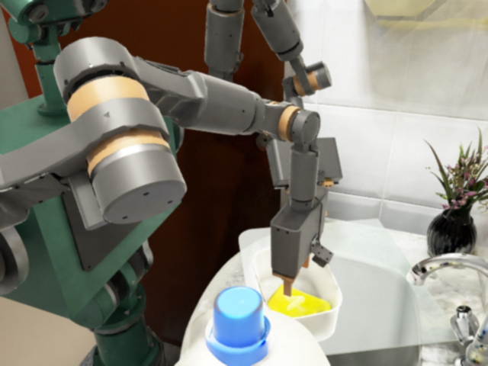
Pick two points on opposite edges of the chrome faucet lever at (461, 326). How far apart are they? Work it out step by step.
Physical size ≈ 4.7 cm
Endpoints: (453, 331), (478, 318)
Apparent size = √((478 - 453)² + (331 - 318)²) = 28 px
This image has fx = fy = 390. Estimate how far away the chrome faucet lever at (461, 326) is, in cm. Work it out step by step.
Distance = focal length · physical size / apparent size = 390 · 4.7 / 28 = 65.5 cm
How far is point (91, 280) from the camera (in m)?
0.561
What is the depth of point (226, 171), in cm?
112.8
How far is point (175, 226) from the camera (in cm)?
131.0
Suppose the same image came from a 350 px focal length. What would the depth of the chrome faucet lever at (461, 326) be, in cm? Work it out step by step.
Distance = focal length · physical size / apparent size = 350 · 4.7 / 28 = 58.8 cm
